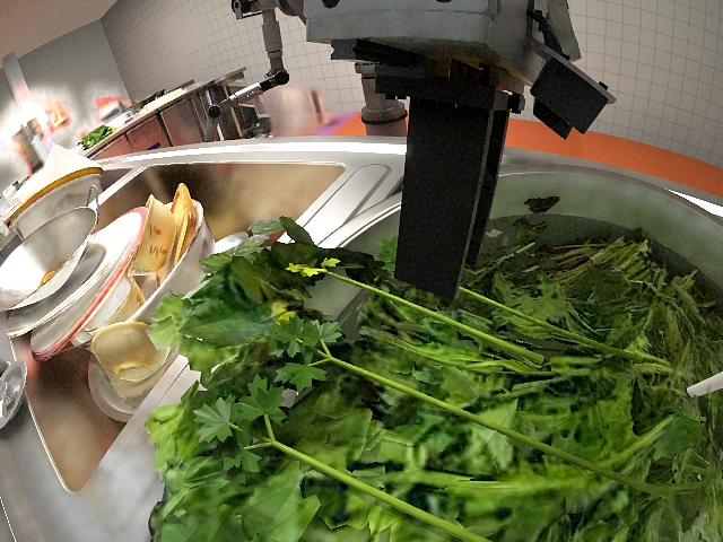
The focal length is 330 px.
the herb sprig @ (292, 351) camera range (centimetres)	13
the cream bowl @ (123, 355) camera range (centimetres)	30
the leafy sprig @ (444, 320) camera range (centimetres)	17
